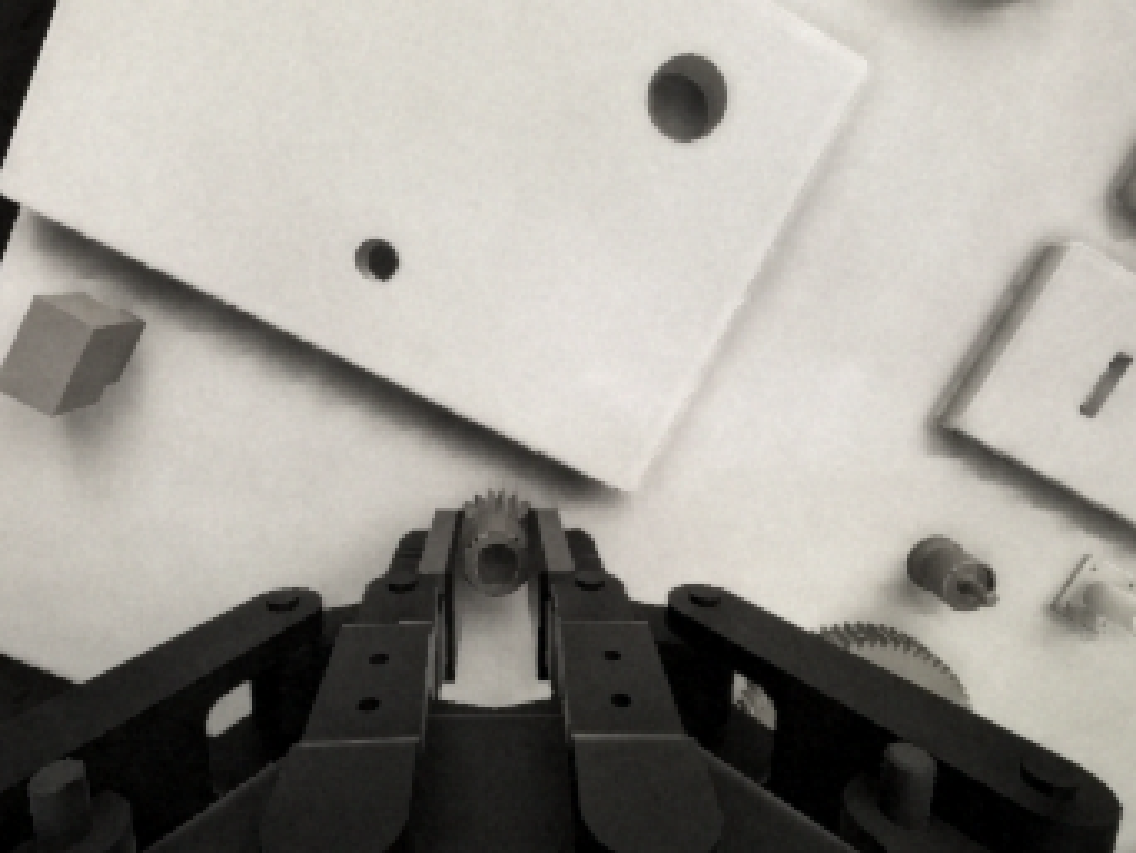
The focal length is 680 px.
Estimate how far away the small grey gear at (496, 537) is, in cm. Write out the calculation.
Real size ≈ 2.4 cm
Endpoints: (496, 497), (496, 596)
Size in pixels = 596 − 497 = 99 px
Depth = focal length × real size / size in pixels = 680 × 2.4 / 99 = 16.5 cm
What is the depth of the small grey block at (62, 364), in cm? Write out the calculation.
Real size ≈ 2.6 cm
Endpoints: (40, 410), (96, 298)
Size in pixels = √((96 − 40)² + (410 − 298)²) = 125 px
Depth = focal length × real size / size in pixels = 680 × 2.6 / 125 = 14.1 cm
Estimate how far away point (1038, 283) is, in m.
0.159
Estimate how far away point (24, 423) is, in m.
0.162
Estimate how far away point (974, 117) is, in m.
0.156
